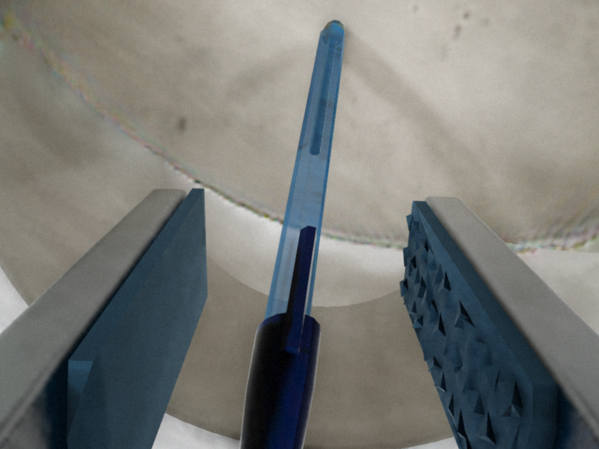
Of the surface at (x=380, y=349) and the surface at (x=397, y=396), nearest the camera position is the surface at (x=397, y=396).
The surface at (x=314, y=338) appears at a camera distance of 0.099 m.
Seen from the camera, the surface at (x=558, y=59) lies at a depth of 0.157 m.
The distance between the lens and the surface at (x=4, y=59) is 0.128 m.
From where the picture was taken, the surface at (x=534, y=77) is about 0.163 m away.
